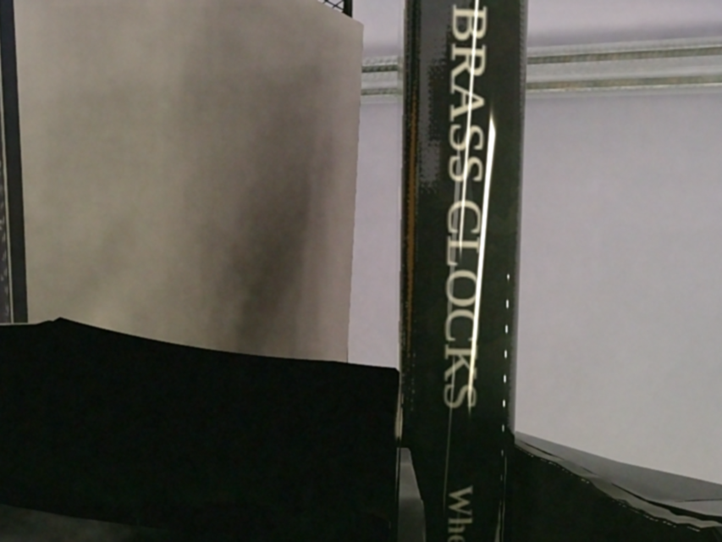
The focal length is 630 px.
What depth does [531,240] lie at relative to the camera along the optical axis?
479 mm

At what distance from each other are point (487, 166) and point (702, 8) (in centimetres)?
49.9

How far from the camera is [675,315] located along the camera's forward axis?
0.418 metres

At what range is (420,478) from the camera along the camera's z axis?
0.083 metres

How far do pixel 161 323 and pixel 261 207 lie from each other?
0.050 metres

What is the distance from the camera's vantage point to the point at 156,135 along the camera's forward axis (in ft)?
0.509

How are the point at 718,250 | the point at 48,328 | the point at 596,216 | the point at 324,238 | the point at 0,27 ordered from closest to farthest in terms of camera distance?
the point at 48,328 → the point at 0,27 → the point at 324,238 → the point at 718,250 → the point at 596,216

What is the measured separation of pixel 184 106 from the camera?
162mm

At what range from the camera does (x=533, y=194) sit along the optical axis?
49.8 cm

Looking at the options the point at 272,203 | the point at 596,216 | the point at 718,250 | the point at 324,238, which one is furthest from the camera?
the point at 596,216

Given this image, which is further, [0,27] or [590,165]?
[590,165]

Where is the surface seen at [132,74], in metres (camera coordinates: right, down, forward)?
(-0.053, -0.046, 0.148)

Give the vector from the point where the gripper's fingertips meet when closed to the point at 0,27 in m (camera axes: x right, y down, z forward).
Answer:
(-0.082, -0.071, 0.011)

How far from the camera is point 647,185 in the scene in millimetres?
470

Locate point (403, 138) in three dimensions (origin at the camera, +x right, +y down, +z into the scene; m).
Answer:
(0.005, -0.017, 0.082)

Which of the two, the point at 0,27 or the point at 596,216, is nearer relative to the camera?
the point at 0,27

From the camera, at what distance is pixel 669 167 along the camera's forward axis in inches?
18.57

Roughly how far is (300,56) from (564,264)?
0.313 metres

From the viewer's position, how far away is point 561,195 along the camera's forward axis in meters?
0.490

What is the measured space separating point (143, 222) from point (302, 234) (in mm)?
71

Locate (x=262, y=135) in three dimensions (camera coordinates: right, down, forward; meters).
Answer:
(-0.030, -0.041, 0.191)

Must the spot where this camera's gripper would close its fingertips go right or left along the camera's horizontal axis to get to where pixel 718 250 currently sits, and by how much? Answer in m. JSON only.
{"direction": "right", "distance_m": 0.231}

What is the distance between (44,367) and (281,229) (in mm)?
188

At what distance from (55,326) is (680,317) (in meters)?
0.457

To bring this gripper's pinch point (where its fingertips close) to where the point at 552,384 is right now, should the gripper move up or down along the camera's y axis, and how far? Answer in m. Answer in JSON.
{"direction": "down", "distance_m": 0.051}

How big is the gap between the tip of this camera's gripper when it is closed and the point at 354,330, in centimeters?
38.2

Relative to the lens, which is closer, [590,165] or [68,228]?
[68,228]
